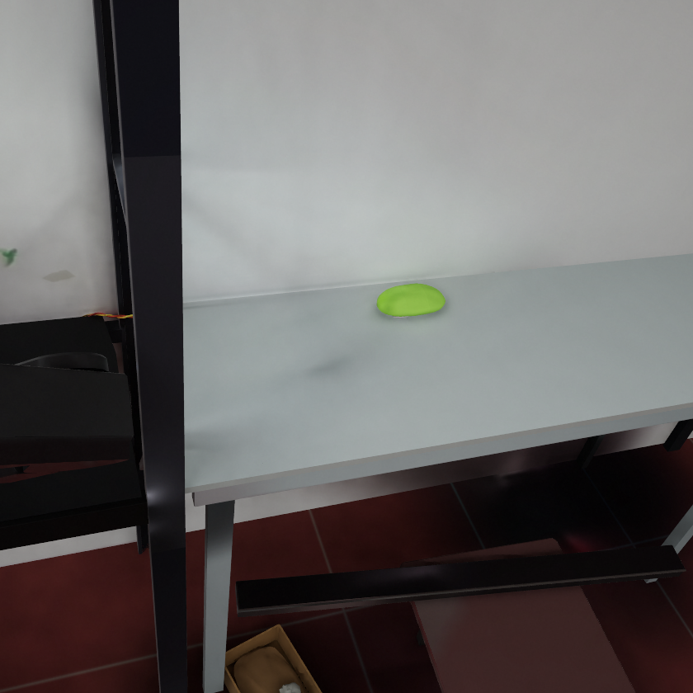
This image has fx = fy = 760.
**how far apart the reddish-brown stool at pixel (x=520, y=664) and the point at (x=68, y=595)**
around 3.2 feet

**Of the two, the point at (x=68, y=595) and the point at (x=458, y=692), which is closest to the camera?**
the point at (x=458, y=692)

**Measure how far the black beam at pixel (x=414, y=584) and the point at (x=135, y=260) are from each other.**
around 2.9 feet

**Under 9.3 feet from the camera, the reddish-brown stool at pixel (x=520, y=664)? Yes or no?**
yes

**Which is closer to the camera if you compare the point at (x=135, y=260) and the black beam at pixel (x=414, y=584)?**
the point at (x=135, y=260)

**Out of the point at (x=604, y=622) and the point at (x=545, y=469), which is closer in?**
the point at (x=604, y=622)

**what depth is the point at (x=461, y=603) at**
around 4.6 feet

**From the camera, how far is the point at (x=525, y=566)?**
around 4.8 feet

